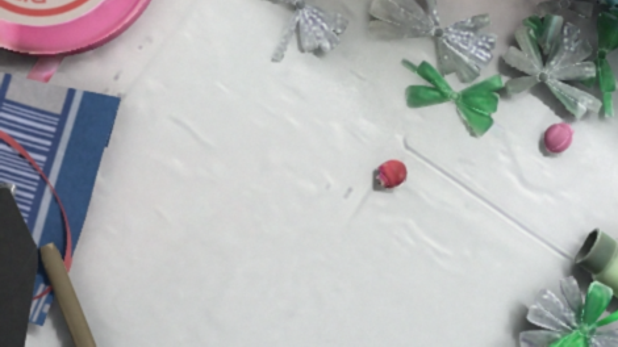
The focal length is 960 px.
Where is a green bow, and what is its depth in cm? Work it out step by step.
Pixel: (475, 108)
Edge pixels: (405, 89), (496, 107)
Span in the image = √((496 - 405)² + (107 - 89)²) = 93 px
Physical span ≈ 3.0 cm
Depth = focal length · physical span / span in the image = 960 · 3.0 / 93 = 31.0 cm
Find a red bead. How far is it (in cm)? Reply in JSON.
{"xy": [392, 170], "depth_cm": 30.1}
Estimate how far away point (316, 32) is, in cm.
30.6
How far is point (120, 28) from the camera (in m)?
0.298
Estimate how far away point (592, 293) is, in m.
0.296
